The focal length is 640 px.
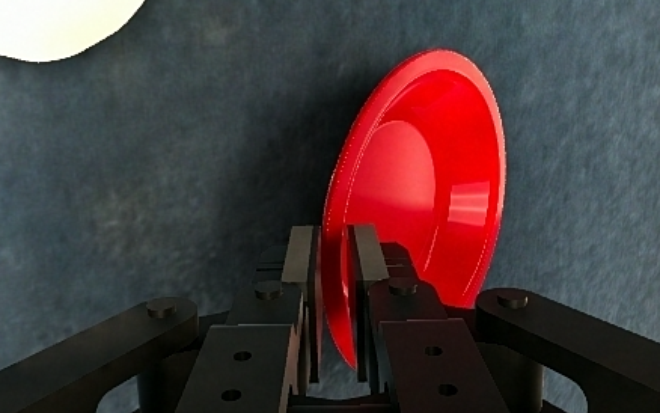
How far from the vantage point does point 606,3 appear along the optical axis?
0.836 ft

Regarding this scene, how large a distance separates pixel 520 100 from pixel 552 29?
0.029 metres

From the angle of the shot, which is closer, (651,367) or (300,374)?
(651,367)

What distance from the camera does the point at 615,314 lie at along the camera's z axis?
12.35 inches

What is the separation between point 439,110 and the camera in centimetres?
19.9

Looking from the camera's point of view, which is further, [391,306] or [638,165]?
[638,165]

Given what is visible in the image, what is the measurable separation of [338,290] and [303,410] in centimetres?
7.4

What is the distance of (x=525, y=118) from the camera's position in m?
0.241

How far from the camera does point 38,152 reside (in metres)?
0.144

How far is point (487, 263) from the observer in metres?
0.223

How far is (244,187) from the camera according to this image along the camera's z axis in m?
0.177

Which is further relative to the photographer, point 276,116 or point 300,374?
point 276,116

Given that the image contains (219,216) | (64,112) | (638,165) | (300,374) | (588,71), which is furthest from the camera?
(638,165)

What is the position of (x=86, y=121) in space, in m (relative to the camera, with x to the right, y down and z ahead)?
(-0.057, -0.020, 0.148)

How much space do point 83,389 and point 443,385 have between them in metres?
0.051

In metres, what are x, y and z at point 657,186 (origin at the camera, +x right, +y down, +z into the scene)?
(0.157, -0.010, 0.310)

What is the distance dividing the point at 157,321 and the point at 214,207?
7.0 centimetres

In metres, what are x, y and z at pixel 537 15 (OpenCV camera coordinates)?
(0.075, -0.069, 0.232)

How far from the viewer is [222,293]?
0.181 m

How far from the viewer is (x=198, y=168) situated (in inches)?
6.61

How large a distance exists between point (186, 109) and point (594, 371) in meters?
0.113

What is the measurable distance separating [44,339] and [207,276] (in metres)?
0.044

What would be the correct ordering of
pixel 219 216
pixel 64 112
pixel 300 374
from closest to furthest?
pixel 300 374 → pixel 64 112 → pixel 219 216
